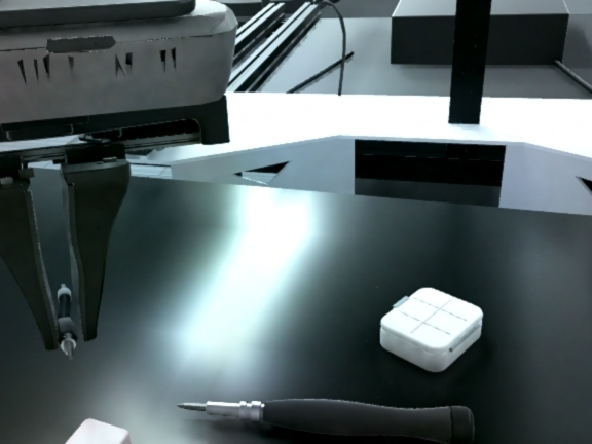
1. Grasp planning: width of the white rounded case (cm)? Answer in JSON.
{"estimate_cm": 4.9}
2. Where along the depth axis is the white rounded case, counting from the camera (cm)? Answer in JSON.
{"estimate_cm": 38.3}
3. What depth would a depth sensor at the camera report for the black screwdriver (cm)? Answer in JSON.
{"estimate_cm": 33.9}
